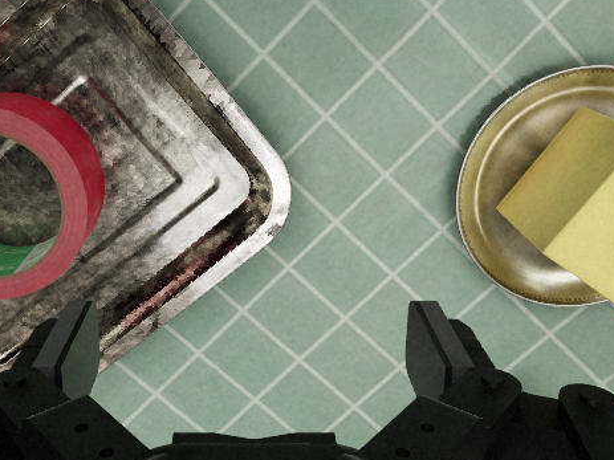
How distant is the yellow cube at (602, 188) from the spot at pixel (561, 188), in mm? 28mm.
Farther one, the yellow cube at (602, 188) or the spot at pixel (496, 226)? The spot at pixel (496, 226).
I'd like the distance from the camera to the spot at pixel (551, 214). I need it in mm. 356mm.
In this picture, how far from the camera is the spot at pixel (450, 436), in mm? 129mm.
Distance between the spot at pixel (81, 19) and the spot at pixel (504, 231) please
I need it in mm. 262mm.
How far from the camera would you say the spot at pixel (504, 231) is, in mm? 415mm.
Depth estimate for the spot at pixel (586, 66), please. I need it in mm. 374mm.
